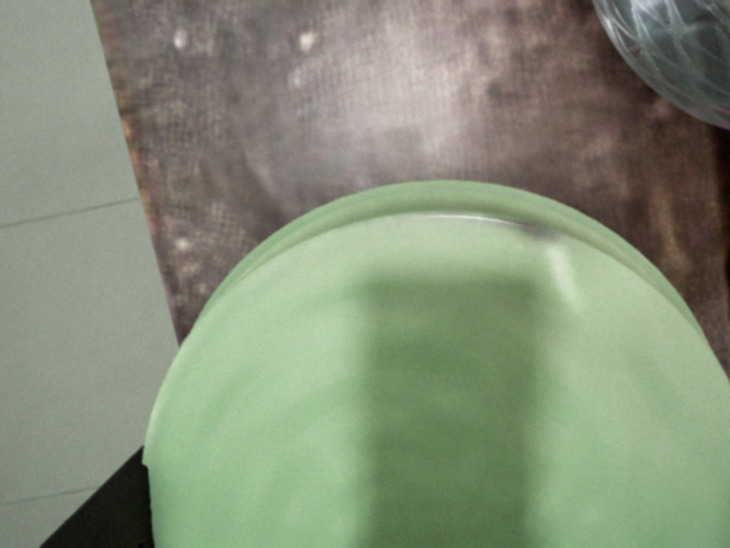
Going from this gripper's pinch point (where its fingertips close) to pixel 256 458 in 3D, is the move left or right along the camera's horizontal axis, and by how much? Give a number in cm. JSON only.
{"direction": "left", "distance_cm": 2.9}

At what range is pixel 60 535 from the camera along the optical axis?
0.324ft

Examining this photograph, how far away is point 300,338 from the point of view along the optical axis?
10.8 cm

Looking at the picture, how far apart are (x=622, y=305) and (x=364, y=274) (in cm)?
3.6

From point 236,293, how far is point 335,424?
0.02 metres

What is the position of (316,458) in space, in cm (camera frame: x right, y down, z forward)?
(-0.7, 2.8, 11.2)

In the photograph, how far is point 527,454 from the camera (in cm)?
10.7

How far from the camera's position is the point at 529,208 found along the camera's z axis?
11.1 cm

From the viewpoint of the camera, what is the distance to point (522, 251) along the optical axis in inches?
3.99

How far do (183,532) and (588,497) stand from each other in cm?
6.2

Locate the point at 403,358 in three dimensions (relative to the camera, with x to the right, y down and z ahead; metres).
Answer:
(0.006, 0.012, 0.107)

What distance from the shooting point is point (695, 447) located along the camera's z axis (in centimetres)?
10.5

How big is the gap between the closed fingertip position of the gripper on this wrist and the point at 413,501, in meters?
0.01

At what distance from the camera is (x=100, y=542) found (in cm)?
9.9

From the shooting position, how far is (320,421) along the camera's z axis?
111 mm

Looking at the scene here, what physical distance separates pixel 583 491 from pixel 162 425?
0.208 feet

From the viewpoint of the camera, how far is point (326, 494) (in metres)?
0.11

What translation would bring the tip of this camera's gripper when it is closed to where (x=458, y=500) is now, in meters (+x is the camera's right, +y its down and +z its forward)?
(0.001, 0.002, -0.014)

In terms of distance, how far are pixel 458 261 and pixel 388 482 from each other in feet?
0.12

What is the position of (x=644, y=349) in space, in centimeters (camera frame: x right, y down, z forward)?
(3.9, 1.1, 10.2)

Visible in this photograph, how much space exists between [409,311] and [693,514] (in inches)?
2.04
